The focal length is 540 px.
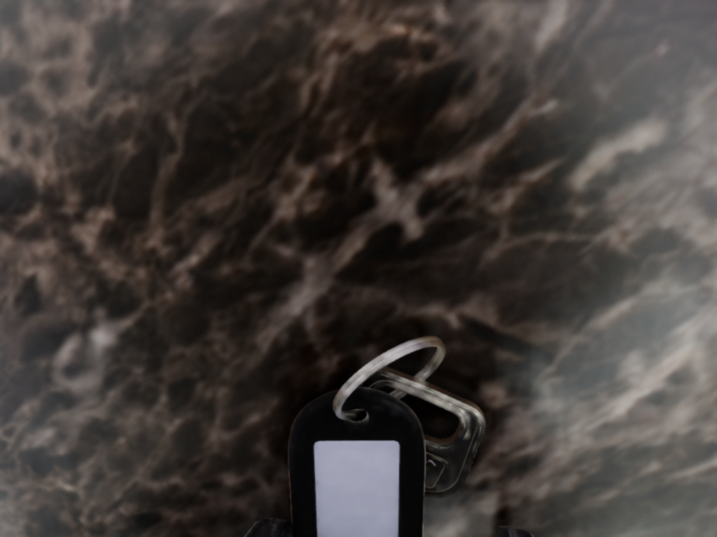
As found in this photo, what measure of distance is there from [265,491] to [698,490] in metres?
0.073

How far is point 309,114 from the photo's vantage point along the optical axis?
0.257ft

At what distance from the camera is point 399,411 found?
0.267 feet

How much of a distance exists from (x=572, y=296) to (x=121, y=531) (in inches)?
3.47

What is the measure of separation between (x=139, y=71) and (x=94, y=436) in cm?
6.1

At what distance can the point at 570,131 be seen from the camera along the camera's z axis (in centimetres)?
7.7

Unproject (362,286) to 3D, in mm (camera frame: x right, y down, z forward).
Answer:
(1, 3, 84)

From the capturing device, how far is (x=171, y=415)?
9.1 cm

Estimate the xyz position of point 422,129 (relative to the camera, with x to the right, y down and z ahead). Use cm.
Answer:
(0.9, -2.0, 7.8)

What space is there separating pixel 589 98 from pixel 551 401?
47 mm

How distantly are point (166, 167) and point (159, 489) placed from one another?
0.056m

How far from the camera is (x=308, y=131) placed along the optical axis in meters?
0.079

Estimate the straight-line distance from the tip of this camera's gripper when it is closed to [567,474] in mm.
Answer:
33

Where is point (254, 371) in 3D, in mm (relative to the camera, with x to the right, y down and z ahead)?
(-17, 17, 89)

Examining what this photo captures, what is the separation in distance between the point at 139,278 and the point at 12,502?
0.050 m

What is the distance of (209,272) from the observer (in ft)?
0.278

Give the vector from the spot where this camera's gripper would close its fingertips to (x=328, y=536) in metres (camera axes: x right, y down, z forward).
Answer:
(-0.010, -0.003, -0.002)

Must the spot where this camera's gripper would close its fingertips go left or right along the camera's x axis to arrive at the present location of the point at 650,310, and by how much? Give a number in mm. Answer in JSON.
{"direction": "right", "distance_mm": 40}

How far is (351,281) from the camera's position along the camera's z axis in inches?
3.31

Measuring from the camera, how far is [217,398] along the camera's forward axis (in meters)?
0.090

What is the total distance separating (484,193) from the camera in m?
0.080
